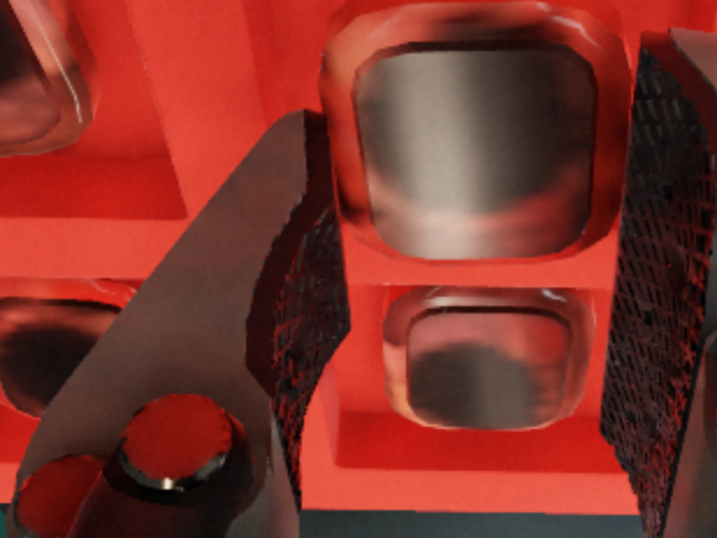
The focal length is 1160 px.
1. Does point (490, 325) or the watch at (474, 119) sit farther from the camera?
point (490, 325)
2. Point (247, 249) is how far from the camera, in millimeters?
107 mm
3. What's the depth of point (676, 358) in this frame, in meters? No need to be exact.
0.10 m
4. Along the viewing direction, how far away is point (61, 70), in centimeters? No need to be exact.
14 cm
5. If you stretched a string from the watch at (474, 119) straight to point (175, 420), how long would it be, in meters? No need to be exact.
0.05 m
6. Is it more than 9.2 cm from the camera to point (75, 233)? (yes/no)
yes
